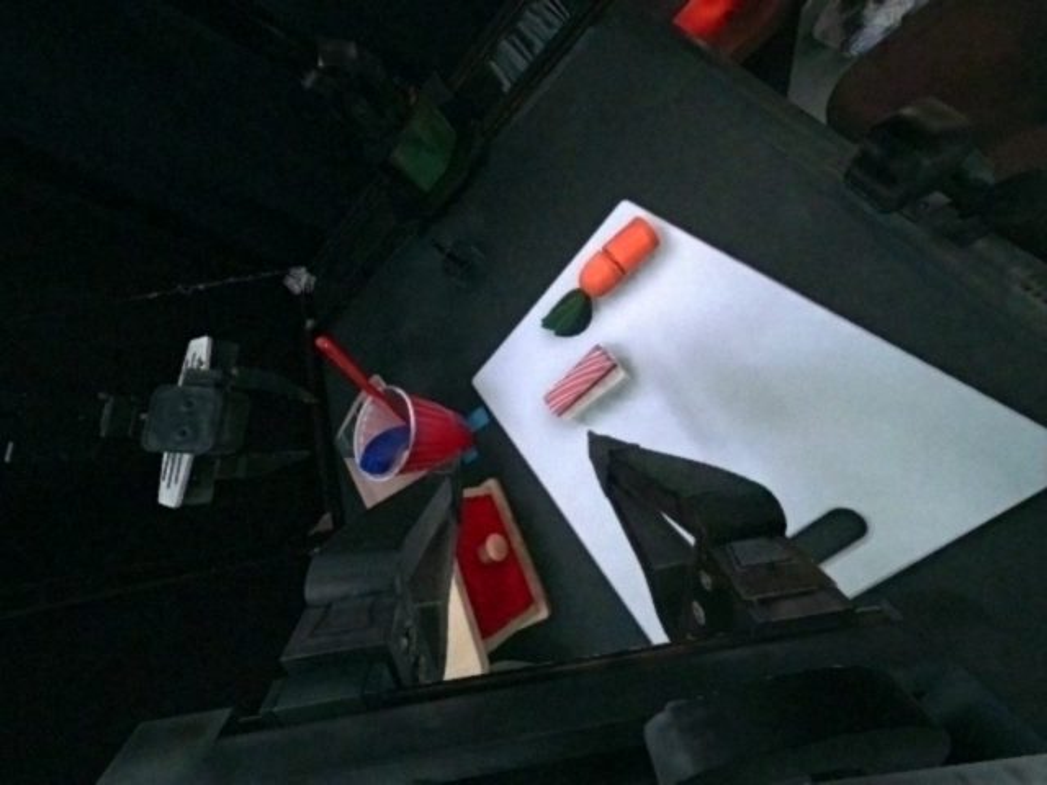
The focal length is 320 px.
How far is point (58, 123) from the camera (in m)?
0.443
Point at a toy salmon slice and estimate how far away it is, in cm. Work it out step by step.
Position in the image: (596, 360)
Endpoints: (551, 411), (608, 354)
Size in the image = √((608 − 551)² + (411 − 354)²) = 81 px
Physical size ≈ 7.6 cm
Distance = focal length × physical size / size in the image = 320 × 7.6 / 81 = 30.0 cm
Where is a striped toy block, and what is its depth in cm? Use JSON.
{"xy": [615, 383], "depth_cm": 29.1}
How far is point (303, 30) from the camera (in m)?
0.490
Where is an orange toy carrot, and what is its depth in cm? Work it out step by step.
Position in the image: (565, 324)
Endpoints: (555, 335), (613, 261)
Size in the image = √((613 − 555)² + (335 − 261)²) = 94 px
Physical size ≈ 9.2 cm
Distance = focal length × physical size / size in the image = 320 × 9.2 / 94 = 31.3 cm
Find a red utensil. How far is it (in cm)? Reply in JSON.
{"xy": [396, 416], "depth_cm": 34.8}
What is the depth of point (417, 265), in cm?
54.0
